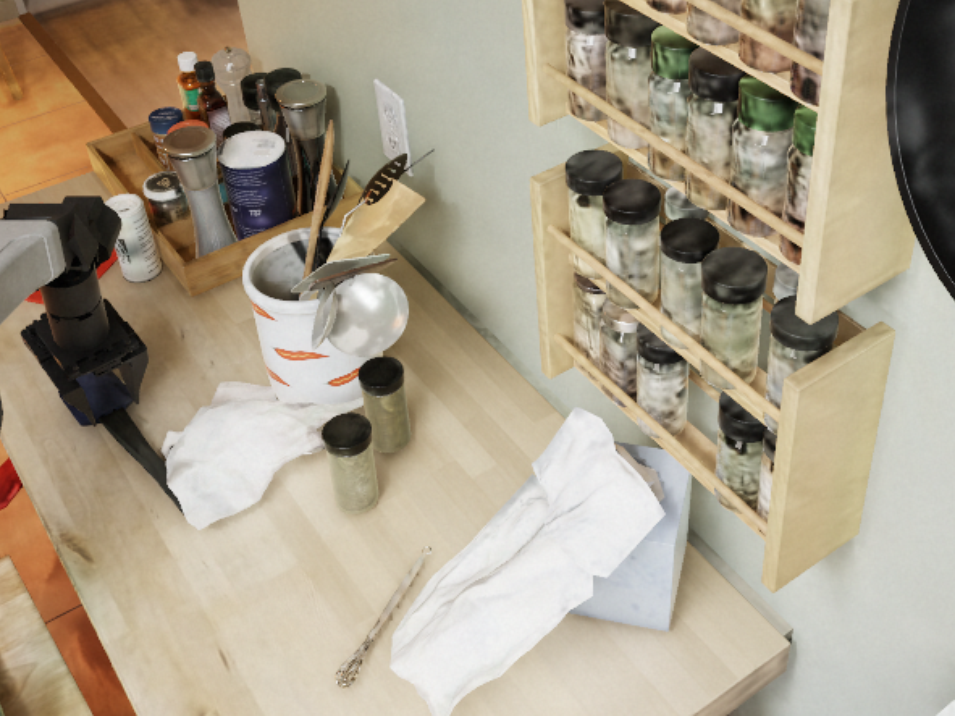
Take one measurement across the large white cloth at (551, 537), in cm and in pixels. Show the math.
Actual span: about 27.9 cm
Endpoints: (416, 688), (628, 452)
Apparent span = sqrt((628 - 416)^2 + (688 - 452)^2) = 317 px
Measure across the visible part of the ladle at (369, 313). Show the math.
Actual span: about 8.9 cm
Endpoints: (362, 357), (376, 273)
Apparent span = sqrt((376 - 362)^2 + (357 - 273)^2) = 85 px
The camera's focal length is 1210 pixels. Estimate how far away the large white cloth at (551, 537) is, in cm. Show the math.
Depth = focal length * actual span / apparent span = 1210 * 27.9 / 317 = 106.5 cm
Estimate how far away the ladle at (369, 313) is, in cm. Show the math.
Depth = focal length * actual span / apparent span = 1210 * 8.9 / 85 = 126.7 cm
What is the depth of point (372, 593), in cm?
120.6
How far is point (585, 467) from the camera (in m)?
1.105
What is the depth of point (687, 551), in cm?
124.0
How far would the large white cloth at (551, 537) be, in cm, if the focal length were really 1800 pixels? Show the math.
Depth = focal length * actual span / apparent span = 1800 * 27.9 / 317 = 158.4 cm
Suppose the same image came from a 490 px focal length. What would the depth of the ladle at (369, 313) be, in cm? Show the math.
Depth = focal length * actual span / apparent span = 490 * 8.9 / 85 = 51.3 cm
